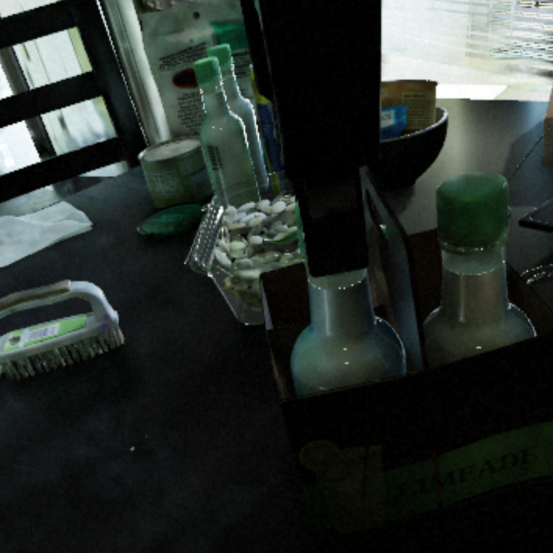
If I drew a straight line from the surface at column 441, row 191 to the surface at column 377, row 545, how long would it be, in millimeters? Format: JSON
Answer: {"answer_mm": 160}
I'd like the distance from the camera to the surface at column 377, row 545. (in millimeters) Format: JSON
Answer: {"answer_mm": 280}
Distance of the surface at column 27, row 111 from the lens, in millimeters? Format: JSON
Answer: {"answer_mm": 1251}
